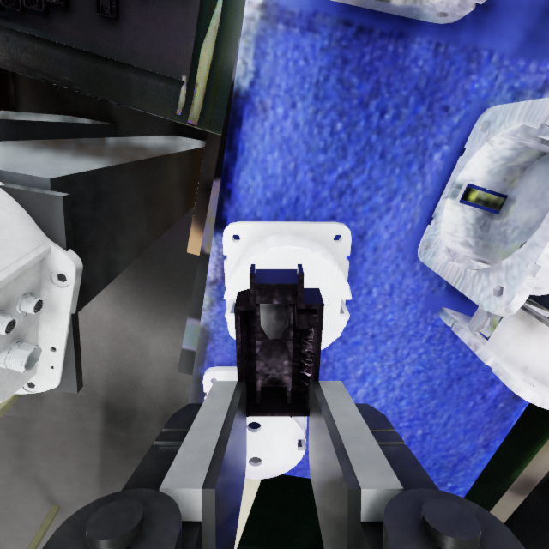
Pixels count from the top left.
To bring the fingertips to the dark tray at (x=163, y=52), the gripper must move 0.10 m to the left, 0.23 m up and 0.25 m forward.
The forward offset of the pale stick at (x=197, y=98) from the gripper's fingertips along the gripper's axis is 0.27 m.
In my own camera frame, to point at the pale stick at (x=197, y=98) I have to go up.
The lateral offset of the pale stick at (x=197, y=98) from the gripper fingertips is 0.08 m to the left.
